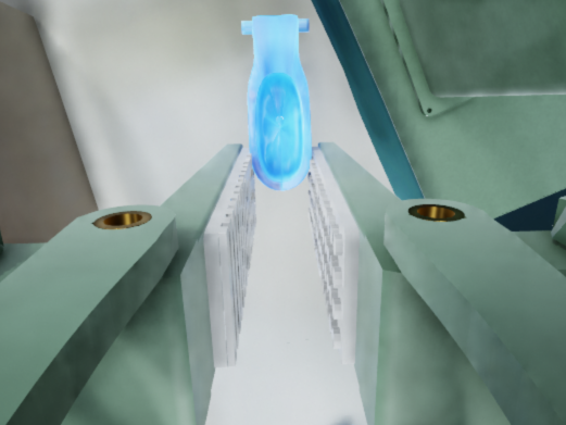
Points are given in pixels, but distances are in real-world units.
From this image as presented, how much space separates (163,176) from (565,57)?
0.904ft

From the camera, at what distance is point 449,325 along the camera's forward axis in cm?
3.3

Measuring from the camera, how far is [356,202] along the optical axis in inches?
2.68

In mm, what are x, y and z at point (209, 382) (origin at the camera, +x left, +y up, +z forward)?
(10, -23, 61)

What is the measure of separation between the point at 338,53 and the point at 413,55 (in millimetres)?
430

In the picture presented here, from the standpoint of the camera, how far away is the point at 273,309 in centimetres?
22.8

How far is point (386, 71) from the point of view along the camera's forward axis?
0.595 metres

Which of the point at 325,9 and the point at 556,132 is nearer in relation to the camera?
the point at 325,9

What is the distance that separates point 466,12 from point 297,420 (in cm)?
37.3

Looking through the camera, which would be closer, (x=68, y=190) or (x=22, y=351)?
(x=22, y=351)

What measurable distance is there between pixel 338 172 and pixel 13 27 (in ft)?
0.518

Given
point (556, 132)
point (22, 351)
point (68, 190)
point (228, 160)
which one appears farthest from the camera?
point (556, 132)

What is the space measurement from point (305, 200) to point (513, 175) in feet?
1.732

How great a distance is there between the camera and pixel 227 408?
0.796ft

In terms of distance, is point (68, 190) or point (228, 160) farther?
point (68, 190)

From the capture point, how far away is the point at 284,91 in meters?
0.119

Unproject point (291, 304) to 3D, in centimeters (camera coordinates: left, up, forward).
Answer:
(-0.5, -4.8, 22.8)

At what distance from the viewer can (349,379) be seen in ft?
0.783

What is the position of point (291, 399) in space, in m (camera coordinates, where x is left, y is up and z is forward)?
(-0.005, -0.102, 0.241)

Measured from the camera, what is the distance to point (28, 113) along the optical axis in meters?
0.170

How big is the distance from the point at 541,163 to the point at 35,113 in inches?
25.62

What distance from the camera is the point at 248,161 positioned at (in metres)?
0.104

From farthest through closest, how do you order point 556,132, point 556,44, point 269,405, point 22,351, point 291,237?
point 556,132, point 556,44, point 269,405, point 291,237, point 22,351
